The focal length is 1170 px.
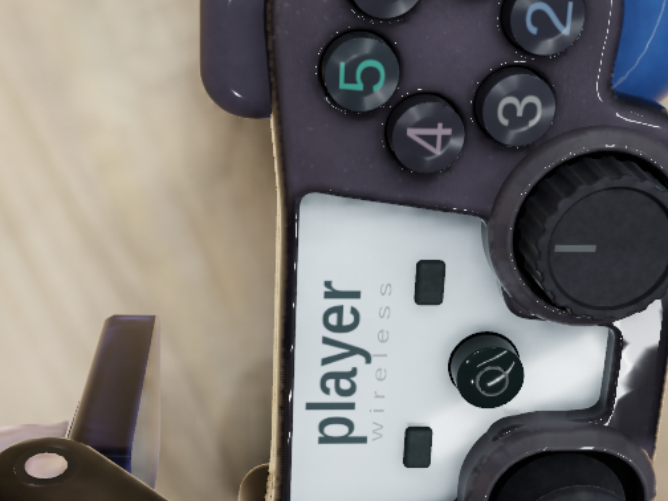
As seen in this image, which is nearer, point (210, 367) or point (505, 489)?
point (505, 489)

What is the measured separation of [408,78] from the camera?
149 mm

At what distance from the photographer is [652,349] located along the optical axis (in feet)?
0.545

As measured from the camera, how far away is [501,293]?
162 mm

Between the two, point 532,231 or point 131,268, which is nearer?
point 532,231

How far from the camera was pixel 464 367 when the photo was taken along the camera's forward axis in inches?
6.42

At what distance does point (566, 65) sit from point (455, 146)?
0.018 metres

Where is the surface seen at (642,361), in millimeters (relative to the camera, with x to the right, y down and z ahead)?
(43, 16, 167)

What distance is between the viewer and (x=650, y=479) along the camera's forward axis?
0.171 meters

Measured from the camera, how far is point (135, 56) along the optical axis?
185 mm

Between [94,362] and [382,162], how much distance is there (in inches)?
1.79

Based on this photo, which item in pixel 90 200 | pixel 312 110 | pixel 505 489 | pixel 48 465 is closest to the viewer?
pixel 48 465

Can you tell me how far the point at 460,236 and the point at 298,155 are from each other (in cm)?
2.6

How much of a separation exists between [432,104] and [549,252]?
0.024m

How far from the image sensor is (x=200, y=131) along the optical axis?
0.626 feet

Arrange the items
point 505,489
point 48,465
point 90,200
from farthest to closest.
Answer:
point 90,200 → point 505,489 → point 48,465

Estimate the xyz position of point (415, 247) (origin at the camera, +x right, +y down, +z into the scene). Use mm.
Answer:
(11, 0, 161)

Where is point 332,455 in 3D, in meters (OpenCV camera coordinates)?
(0.000, 0.030, 0.171)

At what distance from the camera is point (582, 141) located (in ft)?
0.501

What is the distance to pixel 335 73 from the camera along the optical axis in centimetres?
14.5

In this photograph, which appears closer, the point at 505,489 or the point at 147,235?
the point at 505,489

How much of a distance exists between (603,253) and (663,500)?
0.100 m
